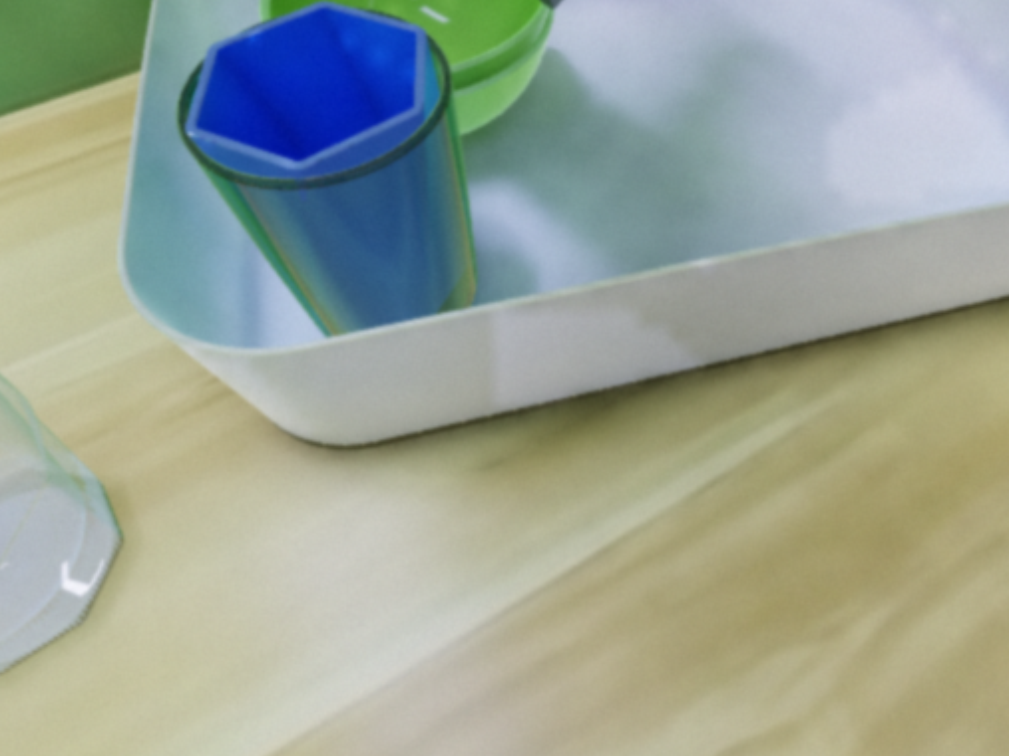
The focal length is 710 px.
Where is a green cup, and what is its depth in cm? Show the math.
Location: (406, 267)
Opposite edges: (227, 203), (465, 169)
Size in pixels = √((465 − 227)² + (203 − 169)²) = 240 px
Real size ≈ 6.7 cm
Depth = focal length × real size / size in pixels = 710 × 6.7 / 240 = 19.8 cm
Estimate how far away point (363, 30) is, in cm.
21.3
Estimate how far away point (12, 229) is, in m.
0.302
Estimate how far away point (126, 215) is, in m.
0.205
